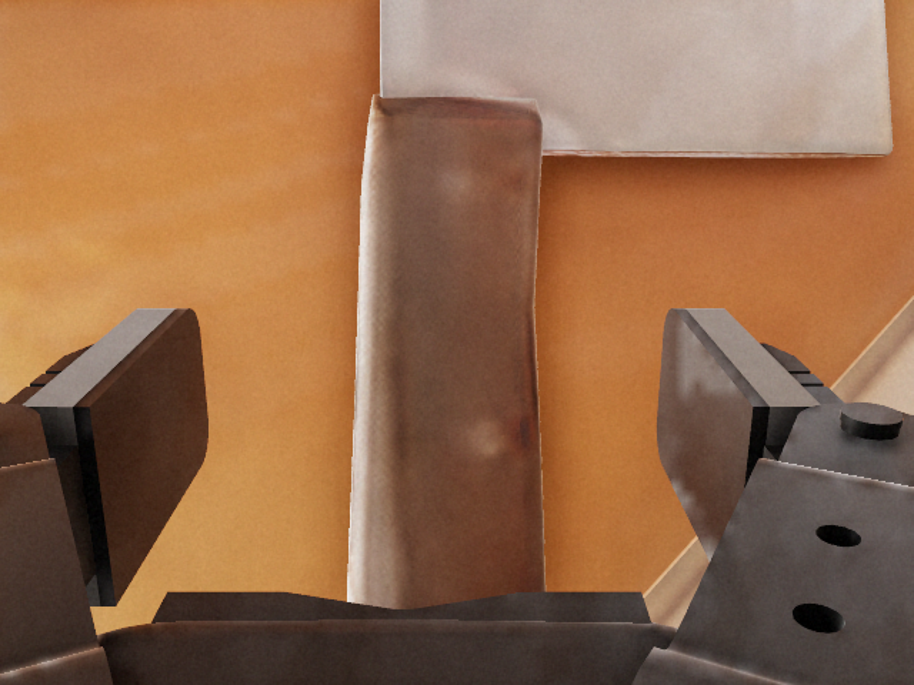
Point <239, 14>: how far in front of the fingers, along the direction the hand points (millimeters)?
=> Around 87 mm
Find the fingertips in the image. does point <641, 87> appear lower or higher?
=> Higher
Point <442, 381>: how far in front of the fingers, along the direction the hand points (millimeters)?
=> Around 30 mm
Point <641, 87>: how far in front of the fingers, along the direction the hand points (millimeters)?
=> Around 69 mm
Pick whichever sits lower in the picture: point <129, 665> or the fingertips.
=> Point <129, 665>
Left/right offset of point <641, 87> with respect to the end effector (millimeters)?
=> Right by 39 mm
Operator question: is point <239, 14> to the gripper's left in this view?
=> Yes
